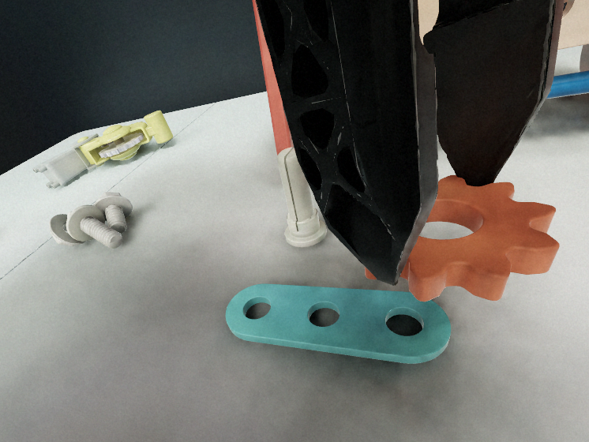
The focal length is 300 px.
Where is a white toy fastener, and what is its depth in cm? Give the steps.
Position in the image: (299, 191)
Endpoints: (277, 164), (311, 246)
Apparent size = sqrt((311 - 277)^2 + (246 - 164)^2) = 89 px
True size: about 5.4 cm
Depth = focal length * true size / apparent size = 300 * 5.4 / 89 = 18.2 cm
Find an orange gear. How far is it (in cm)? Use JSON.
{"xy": [455, 261], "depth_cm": 7.8}
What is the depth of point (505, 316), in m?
0.127
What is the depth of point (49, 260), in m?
0.274
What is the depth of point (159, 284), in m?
0.205
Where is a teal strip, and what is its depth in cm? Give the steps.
Position in the image: (354, 308)
Endpoints: (228, 302), (450, 334)
Apparent size = sqrt((450 - 228)^2 + (334 - 302)^2) = 224 px
True size: about 10.4 cm
Depth = focal length * true size / apparent size = 300 * 10.4 / 224 = 13.9 cm
